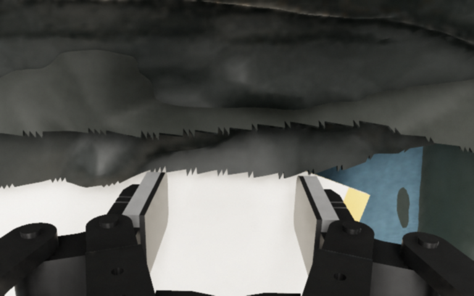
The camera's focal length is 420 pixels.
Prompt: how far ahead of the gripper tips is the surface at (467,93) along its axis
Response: I'd say 0.3 in.

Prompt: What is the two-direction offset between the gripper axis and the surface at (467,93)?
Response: The gripper should go 3.3 in right and 1.5 in up.

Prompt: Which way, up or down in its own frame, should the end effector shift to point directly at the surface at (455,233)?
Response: In gripper coordinates, the vertical direction toward the surface at (455,233) is down.

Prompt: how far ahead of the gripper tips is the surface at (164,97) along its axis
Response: I'd say 0.2 in.

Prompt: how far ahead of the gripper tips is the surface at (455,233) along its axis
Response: I'd say 1.6 in.

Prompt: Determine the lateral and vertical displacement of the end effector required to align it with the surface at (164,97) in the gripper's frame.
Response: The alignment correction needed for the surface at (164,97) in the end effector's frame is 0.9 in left and 1.5 in up.

